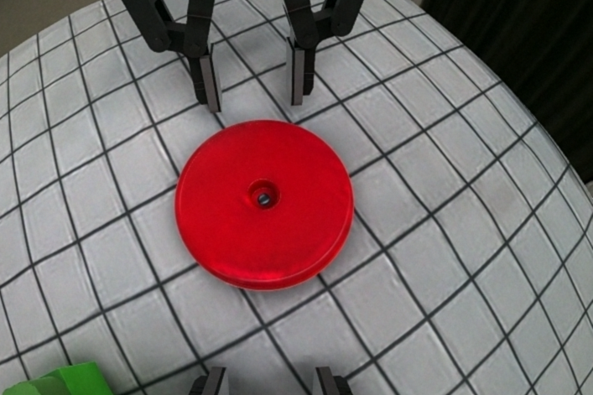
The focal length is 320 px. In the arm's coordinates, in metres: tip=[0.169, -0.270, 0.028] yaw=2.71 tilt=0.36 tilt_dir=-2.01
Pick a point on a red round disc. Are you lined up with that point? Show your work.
Red round disc: pixel (293, 226)
Spot straight below the gripper: (270, 382)
Error right in the image ≈ 0.012 m
Error up in the image ≈ 0.081 m
Image right, in the arm's axes = (cos(yaw), sin(yaw)) = (cos(2.71), sin(2.71)) = (-0.908, 0.418)
Image up, in the arm's axes = (-sin(yaw), cos(yaw)) = (-0.418, -0.908)
Move = error right × image right + error up × image up = 0.012 × (-0.908, 0.418) + 0.081 × (-0.418, -0.908) = (-0.045, -0.069) m
Target = tip + move = (0.169, -0.270) + (-0.045, -0.069) = (0.124, -0.339) m
Distance to move = √((-0.045)² + (-0.069)²) = 0.082 m
Lined up (within 0.02 m)? 0.082 ≥ 0.02, so no
